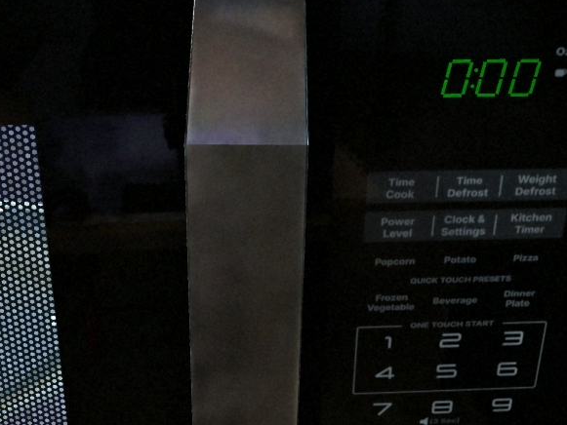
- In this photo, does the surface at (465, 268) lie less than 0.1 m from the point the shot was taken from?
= No
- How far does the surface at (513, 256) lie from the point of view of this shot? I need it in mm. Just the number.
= 241
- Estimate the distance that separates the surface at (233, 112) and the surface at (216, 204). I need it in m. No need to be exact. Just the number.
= 0.02
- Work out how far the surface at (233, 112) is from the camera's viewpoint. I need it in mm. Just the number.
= 156
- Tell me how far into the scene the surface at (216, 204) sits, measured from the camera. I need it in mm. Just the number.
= 157
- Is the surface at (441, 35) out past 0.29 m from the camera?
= No
